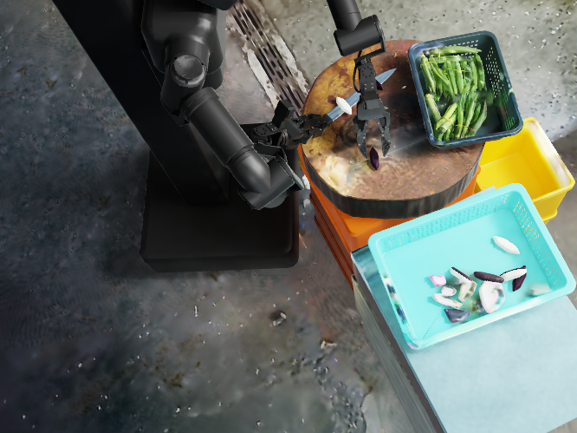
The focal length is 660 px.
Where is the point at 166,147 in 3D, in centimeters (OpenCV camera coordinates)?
(-38.9, -22.1, 212.5)

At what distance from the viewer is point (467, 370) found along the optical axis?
5.282 feet

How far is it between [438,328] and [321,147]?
643mm

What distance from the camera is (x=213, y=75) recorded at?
1.746m

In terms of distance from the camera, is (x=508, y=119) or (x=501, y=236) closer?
(x=501, y=236)

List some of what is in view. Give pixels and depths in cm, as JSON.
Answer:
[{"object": "teal plastic basket", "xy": [411, 302], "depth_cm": 168.7}]

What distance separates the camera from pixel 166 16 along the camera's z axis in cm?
153.0

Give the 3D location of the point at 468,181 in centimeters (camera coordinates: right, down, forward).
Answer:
(53.6, -10.3, 197.6)

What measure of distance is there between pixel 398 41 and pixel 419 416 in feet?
3.778

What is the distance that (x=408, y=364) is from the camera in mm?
1668

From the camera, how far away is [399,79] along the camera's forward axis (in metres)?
2.031

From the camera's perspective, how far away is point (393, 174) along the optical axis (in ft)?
6.263

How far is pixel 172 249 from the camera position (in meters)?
2.489

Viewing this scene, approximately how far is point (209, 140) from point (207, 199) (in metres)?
1.011

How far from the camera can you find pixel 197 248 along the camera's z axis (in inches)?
97.53

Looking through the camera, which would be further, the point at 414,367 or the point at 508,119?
the point at 508,119

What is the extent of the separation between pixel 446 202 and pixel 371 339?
68.5 centimetres

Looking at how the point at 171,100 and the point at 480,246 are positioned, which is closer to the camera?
the point at 171,100
